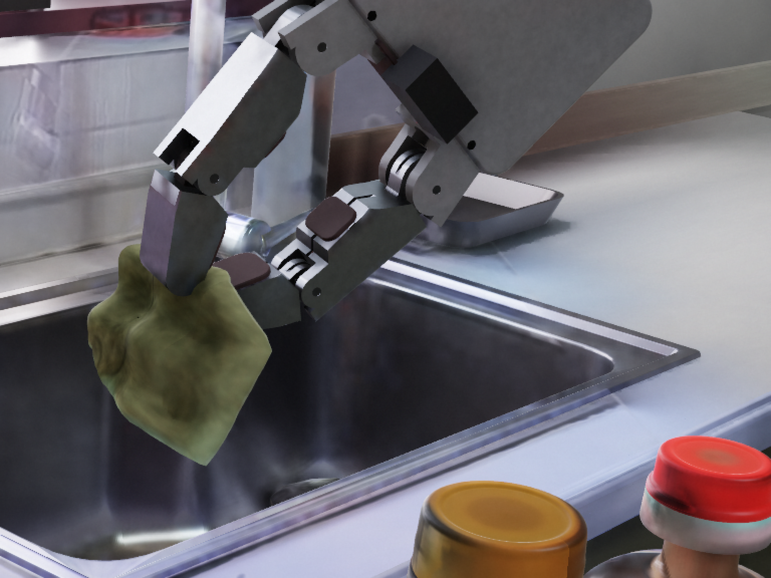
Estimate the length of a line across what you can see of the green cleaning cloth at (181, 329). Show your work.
Real size: about 8.6 cm
Opposite edges: (131, 423), (215, 267)
Apparent size = sqrt((215 - 131)^2 + (423 - 267)^2) = 177 px
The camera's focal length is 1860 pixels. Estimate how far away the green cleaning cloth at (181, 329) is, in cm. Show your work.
Depth = focal length * real size / apparent size = 1860 * 8.6 / 177 = 90.4 cm
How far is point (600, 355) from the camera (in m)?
1.472
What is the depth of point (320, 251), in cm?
93.7
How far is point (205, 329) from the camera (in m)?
0.896
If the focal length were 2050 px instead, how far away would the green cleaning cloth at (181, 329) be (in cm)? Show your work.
Depth = focal length * real size / apparent size = 2050 * 8.6 / 177 = 99.6 cm
